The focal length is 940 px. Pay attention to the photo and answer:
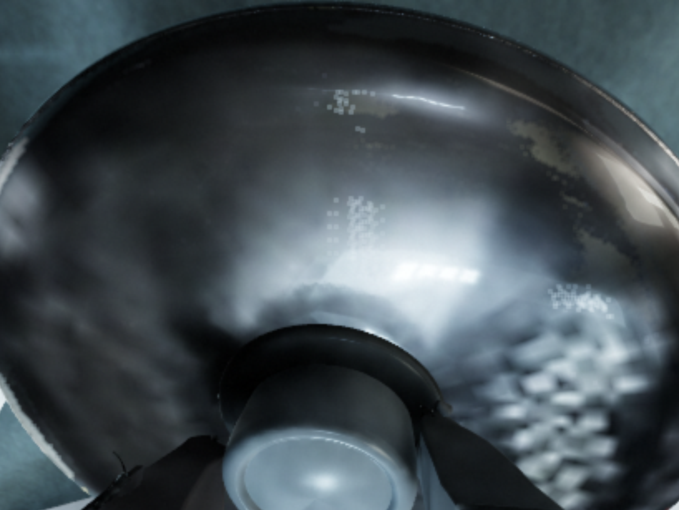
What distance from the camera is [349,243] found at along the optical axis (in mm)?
121

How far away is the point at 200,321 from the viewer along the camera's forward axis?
0.434 ft

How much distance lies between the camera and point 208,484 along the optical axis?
124 millimetres

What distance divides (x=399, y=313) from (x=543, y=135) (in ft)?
0.104

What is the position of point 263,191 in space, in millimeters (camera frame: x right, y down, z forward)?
(-9, -8, 118)

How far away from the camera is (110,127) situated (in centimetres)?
11.9

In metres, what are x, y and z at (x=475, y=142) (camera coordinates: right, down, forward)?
(0.016, -0.013, 0.110)

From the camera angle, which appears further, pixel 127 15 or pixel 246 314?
pixel 127 15

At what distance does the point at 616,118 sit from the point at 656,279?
2.1 centimetres

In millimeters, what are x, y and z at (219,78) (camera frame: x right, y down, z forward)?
(-14, -21, 113)

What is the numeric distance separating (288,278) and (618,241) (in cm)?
4.3

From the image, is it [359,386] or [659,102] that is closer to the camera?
[359,386]

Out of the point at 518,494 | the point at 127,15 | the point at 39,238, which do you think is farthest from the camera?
the point at 127,15

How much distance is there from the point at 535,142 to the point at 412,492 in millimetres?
50

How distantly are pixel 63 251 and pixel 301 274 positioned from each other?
0.108 ft

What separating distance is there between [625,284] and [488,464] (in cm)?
2.8

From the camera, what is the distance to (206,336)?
0.439 feet

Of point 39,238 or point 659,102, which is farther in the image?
point 659,102

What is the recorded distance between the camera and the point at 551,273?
0.390 ft

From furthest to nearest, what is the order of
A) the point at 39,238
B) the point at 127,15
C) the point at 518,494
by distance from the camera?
the point at 127,15, the point at 39,238, the point at 518,494

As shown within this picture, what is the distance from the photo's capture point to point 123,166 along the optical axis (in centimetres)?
12.0

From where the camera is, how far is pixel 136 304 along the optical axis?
0.434ft

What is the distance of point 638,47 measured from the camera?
7.58 inches
